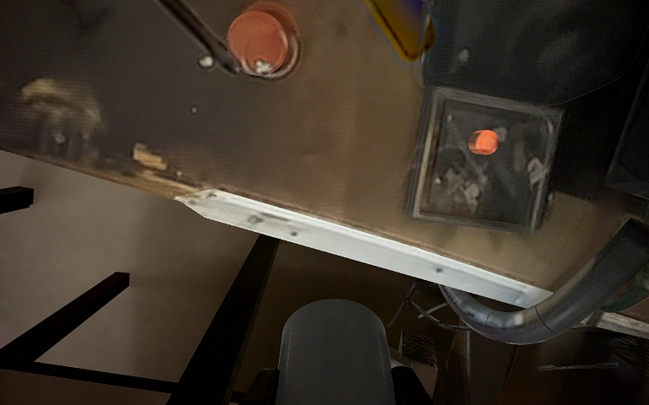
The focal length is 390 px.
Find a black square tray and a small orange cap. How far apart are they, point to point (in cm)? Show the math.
Black square tray: pixel (516, 165), depth: about 21.7 cm
Small orange cap: pixel (479, 142), depth: about 20.4 cm
Difference across the image: about 2.9 cm
Depth difference = 21.7 - 20.4 = 1.3 cm
Distance = sqrt(difference across the image^2 + depth difference^2) = sqrt(2.9^2 + 1.3^2) = 3.2 cm
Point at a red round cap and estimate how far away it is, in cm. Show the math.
Location: (255, 32)
Opposite edges: (256, 11), (256, 75)
Size in the image = 75 - 11 = 64 px
Actual size: about 3.1 cm
Distance = focal length * actual size / size in the image = 390 * 3.1 / 64 = 18.9 cm
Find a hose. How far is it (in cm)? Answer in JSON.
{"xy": [531, 321], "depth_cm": 21.8}
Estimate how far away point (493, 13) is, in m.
0.19
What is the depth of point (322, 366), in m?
0.08
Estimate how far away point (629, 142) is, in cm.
20.7
